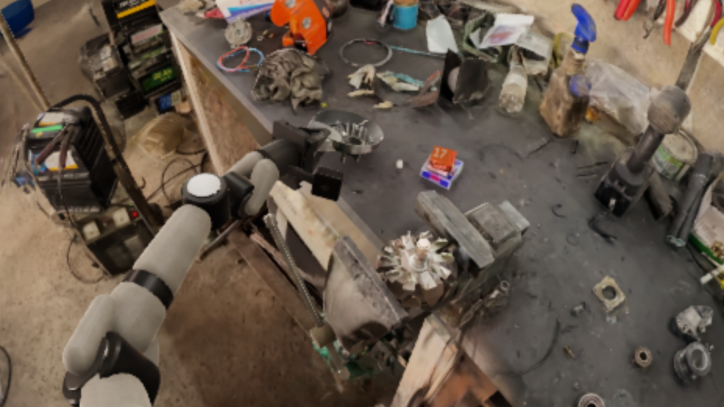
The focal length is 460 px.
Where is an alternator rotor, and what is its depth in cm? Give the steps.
Position in the image: (400, 264)
Endpoints: (399, 238), (443, 300)
Size in pixels = √((443 − 399)² + (300 − 238)²) = 76 px
Actual size ≈ 9.1 cm
Distance from the camera = focal length × actual size ÷ size in pixels = 460 × 9.1 ÷ 76 = 55.1 cm
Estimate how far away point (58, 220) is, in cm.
200.4
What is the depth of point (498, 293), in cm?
59.9
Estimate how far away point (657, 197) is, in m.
0.687
